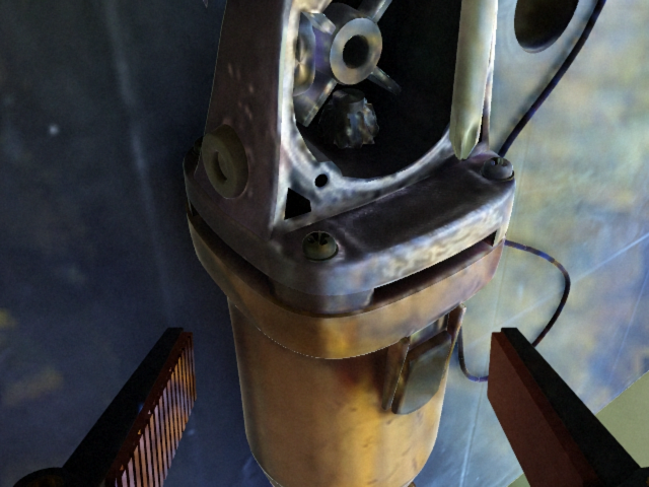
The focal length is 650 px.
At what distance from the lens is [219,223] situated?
0.518ft

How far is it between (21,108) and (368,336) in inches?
3.86

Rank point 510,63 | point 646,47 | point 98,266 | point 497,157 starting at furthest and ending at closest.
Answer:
point 646,47, point 510,63, point 98,266, point 497,157

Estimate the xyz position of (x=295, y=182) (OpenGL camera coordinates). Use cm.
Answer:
(-0.6, 1.3, -14.0)

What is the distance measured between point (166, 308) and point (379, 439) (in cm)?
7.9

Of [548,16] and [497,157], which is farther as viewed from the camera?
[548,16]

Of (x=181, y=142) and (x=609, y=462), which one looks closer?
(x=609, y=462)

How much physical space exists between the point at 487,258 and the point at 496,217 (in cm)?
1.2

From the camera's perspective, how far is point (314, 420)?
0.612ft

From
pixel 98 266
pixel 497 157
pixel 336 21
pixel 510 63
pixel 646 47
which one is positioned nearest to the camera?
pixel 336 21

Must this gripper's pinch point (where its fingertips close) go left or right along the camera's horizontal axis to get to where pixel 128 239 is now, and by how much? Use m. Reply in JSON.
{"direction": "left", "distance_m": 0.062}

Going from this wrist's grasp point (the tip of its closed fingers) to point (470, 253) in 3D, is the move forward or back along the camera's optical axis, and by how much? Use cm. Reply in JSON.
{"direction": "back", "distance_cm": 4.1}

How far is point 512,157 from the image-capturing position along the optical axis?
292 millimetres

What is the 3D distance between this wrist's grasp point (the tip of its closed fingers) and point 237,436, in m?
0.087

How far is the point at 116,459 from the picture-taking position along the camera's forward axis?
12.7cm

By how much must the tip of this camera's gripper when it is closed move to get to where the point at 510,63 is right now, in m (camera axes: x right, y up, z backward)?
(0.069, 0.104, -0.055)

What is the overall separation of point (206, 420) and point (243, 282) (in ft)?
0.367

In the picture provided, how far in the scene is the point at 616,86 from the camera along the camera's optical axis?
319 mm

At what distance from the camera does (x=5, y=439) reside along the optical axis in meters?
0.195

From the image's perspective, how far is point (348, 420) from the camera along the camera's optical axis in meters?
0.184

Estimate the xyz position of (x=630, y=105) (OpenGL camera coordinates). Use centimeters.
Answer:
(15.9, 7.2, -33.7)

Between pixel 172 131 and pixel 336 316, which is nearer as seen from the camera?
pixel 336 316

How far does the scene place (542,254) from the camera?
1.142 feet

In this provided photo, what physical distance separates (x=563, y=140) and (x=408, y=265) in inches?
7.85

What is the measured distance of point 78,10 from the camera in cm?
15.0

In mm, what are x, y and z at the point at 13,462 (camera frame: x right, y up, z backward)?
(-97, -68, -201)

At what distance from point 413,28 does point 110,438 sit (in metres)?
0.123
